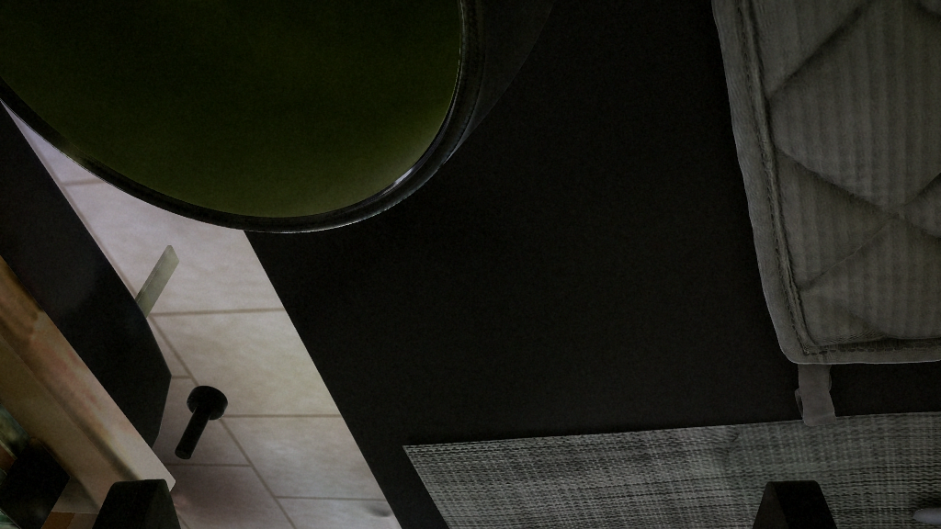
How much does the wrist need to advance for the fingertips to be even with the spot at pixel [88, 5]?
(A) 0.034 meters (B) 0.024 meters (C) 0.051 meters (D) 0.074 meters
D
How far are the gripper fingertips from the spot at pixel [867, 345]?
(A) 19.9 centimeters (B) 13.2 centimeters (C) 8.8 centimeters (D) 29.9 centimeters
A
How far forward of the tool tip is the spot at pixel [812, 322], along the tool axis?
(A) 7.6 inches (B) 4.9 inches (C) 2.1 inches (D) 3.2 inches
B
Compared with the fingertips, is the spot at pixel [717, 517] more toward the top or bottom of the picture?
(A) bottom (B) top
A
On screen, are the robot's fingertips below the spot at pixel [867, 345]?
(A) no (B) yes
B
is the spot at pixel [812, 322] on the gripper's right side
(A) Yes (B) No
A
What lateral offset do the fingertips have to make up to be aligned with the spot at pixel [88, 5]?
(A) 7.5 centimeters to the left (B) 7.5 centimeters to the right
A
